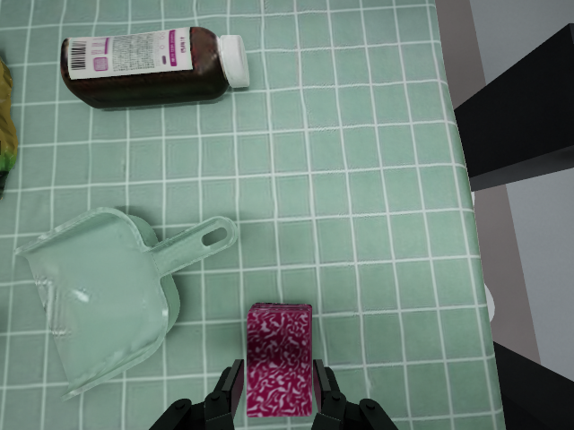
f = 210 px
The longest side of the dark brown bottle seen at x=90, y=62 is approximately 6 in.
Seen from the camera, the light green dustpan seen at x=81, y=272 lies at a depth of 8 in.
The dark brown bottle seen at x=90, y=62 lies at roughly 7 in from the camera.
